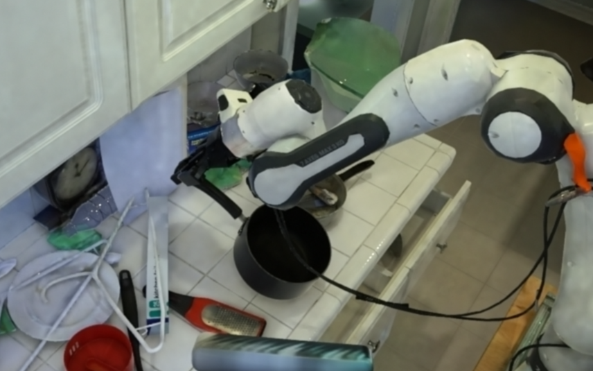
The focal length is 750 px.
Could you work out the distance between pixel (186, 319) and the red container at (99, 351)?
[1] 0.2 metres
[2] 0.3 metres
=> 1
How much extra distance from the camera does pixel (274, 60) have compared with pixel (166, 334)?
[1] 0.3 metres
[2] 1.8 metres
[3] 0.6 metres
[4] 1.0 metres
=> 3
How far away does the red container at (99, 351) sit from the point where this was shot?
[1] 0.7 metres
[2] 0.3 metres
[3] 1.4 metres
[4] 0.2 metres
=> 3
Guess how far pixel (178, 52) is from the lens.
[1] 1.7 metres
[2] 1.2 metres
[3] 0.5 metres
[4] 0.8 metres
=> 2
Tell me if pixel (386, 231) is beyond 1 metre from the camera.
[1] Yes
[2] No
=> 1
